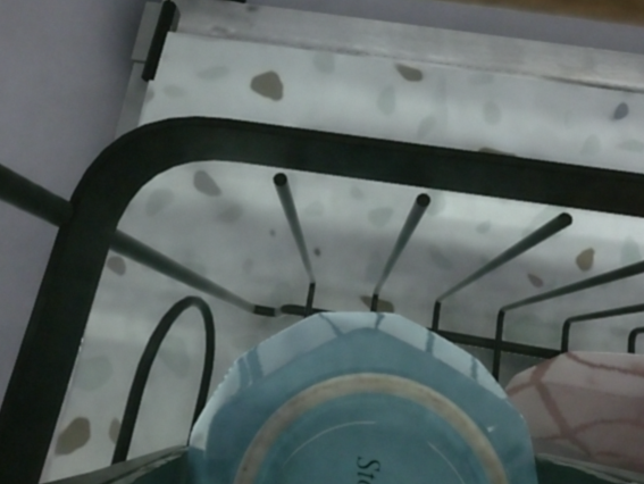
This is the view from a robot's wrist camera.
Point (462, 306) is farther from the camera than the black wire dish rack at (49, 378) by 15.0cm.
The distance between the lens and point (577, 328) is 23.3cm.
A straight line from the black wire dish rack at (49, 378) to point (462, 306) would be 18.6cm long.
